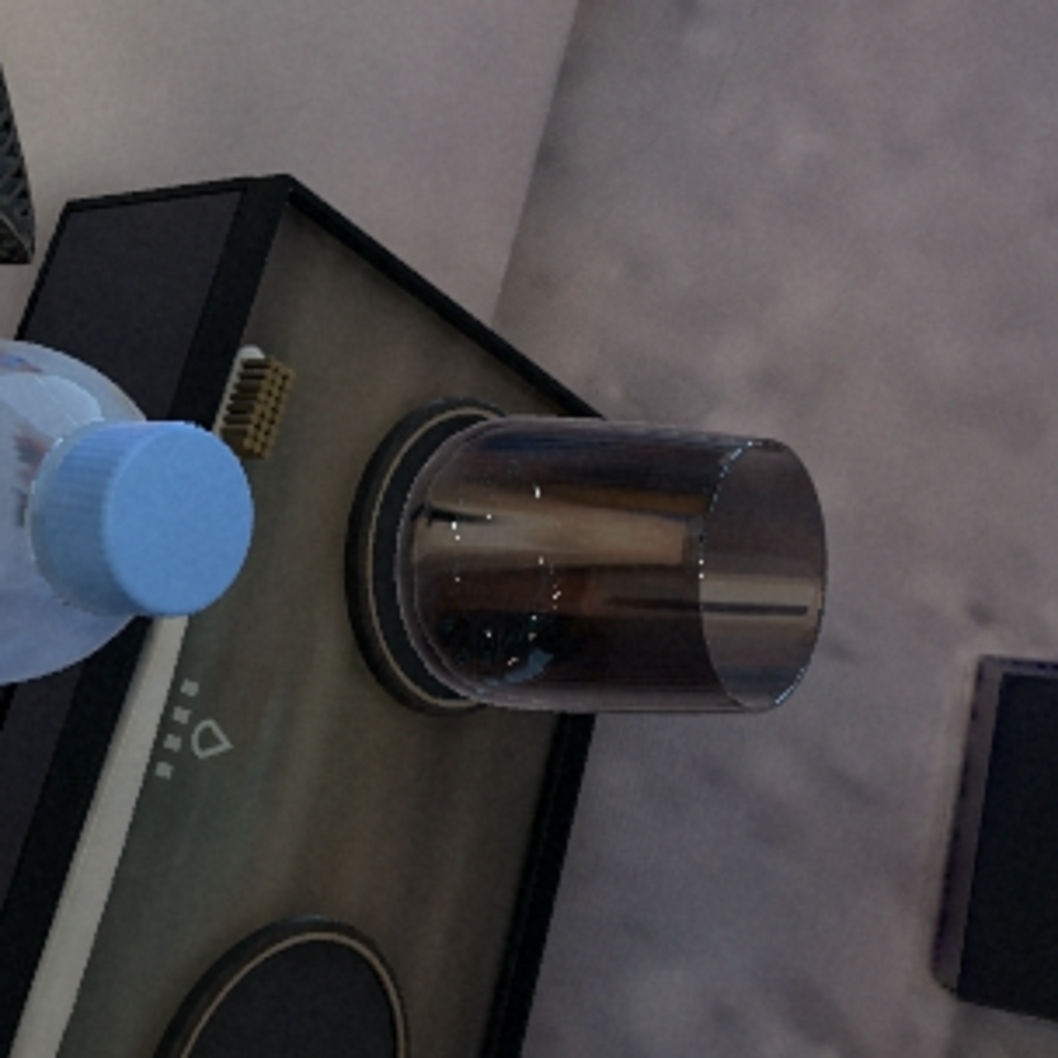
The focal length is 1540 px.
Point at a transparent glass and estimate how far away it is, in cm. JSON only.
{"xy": [586, 600], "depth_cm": 36.8}
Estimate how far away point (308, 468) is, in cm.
38.8
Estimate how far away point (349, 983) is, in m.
0.40
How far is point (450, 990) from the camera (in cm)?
43.4
